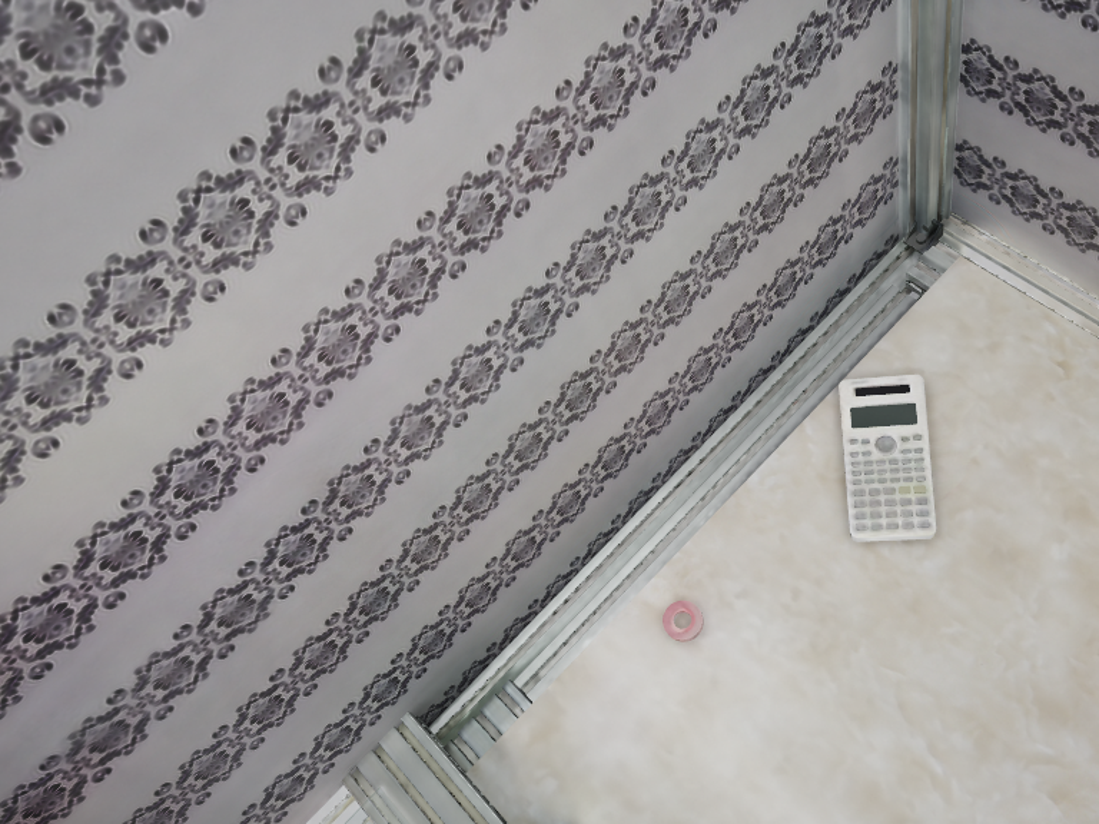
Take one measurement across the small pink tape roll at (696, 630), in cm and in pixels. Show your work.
Actual span: about 3.8 cm
Edge pixels: (669, 606), (698, 635)
Span in pixels = sqrt((698 - 669)^2 + (635 - 606)^2) = 41 px
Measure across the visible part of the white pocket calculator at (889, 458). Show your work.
Actual span: about 7.6 cm
Edge pixels: (844, 462), (929, 455)
Span in pixels = sqrt((929 - 844)^2 + (462 - 455)^2) = 85 px
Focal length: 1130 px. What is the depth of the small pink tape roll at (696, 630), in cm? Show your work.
Distance = focal length * actual span / span in pixels = 1130 * 3.8 / 41 = 104.7 cm
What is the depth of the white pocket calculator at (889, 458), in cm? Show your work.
Distance = focal length * actual span / span in pixels = 1130 * 7.6 / 85 = 101.0 cm
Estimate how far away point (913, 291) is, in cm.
117.3
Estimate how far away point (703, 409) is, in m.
1.137
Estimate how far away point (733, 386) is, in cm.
115.4
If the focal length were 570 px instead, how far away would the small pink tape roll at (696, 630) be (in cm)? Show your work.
Distance = focal length * actual span / span in pixels = 570 * 3.8 / 41 = 52.8 cm
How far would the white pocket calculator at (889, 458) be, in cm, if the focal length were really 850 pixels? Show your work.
Distance = focal length * actual span / span in pixels = 850 * 7.6 / 85 = 76.0 cm
